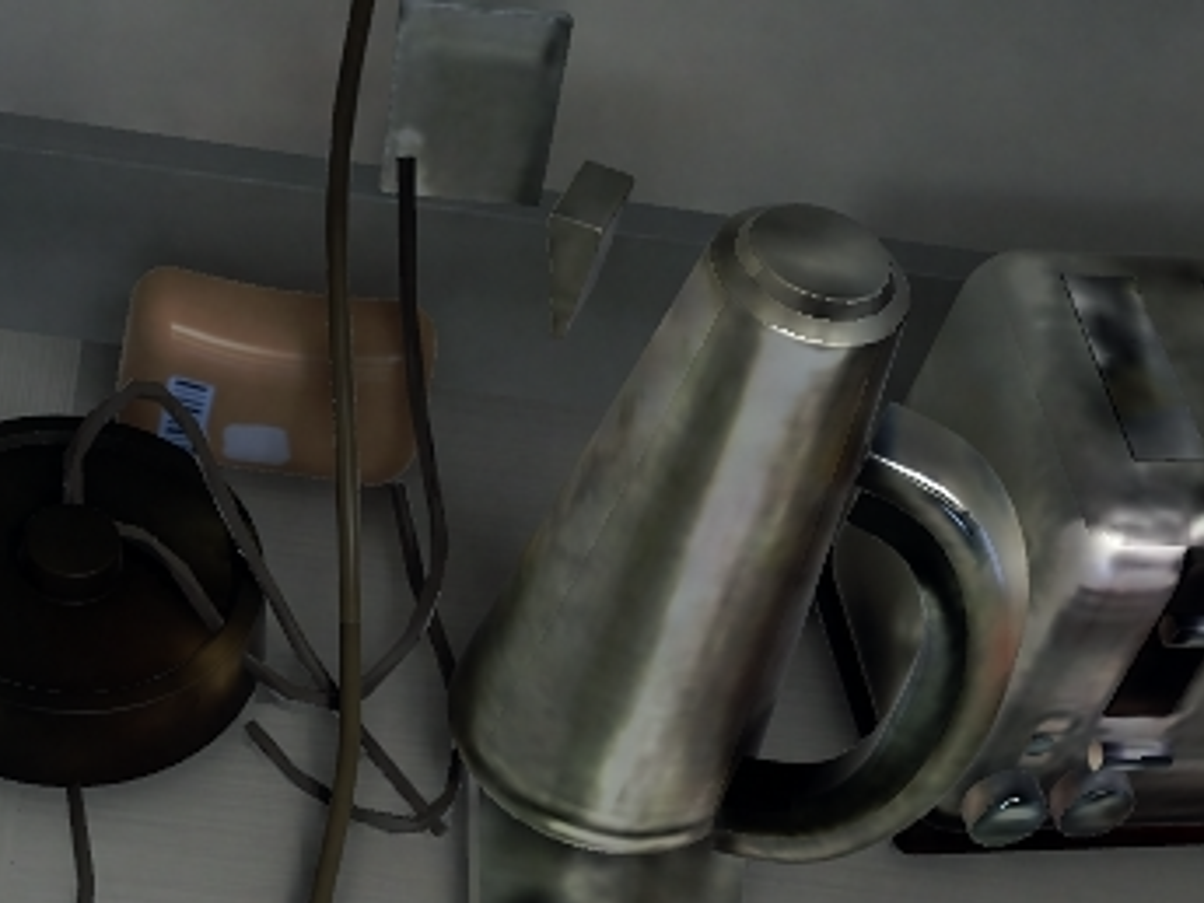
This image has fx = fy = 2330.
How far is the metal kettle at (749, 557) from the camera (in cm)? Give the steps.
Actual size ≈ 15.5 cm
Opposite edges: (581, 456), (1000, 708)
Size in pixels = sqrt((1000 - 581)^2 + (708 - 456)^2) = 489 px
Distance = focal length * actual size / size in pixels = 2330 * 15.5 / 489 = 73.9 cm
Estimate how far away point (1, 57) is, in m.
0.896
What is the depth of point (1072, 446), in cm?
78.2
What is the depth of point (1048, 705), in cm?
81.9
